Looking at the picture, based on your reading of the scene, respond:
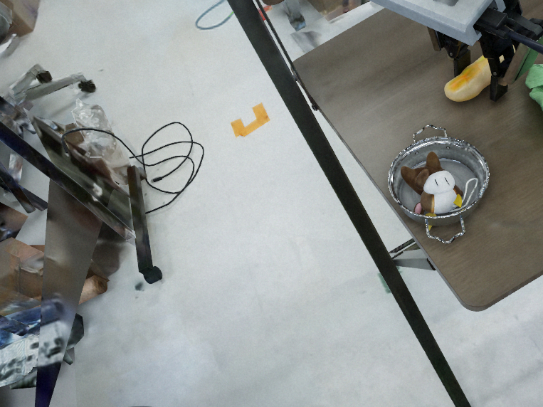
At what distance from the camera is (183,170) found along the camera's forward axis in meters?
1.659

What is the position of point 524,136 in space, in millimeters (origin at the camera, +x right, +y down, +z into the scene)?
(273, -73, 401)

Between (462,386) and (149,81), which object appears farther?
(149,81)

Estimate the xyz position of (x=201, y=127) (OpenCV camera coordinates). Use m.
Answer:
(-0.278, -0.315, 1.757)

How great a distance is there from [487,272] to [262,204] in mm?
1098

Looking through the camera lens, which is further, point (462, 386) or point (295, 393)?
point (295, 393)

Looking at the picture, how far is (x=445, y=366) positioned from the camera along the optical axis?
770 mm

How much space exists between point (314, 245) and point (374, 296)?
0.259 m

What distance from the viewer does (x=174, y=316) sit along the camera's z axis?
131.9 centimetres

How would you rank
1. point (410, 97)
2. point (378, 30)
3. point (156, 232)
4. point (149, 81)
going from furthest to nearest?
point (149, 81), point (156, 232), point (378, 30), point (410, 97)

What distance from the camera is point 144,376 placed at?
4.097 feet

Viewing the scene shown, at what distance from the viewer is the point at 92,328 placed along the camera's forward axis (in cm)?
142.0

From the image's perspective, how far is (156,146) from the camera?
1.800 meters

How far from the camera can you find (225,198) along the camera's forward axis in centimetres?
149.8

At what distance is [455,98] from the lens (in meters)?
0.451

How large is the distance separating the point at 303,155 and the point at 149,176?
652 millimetres

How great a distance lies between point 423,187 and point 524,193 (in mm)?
102
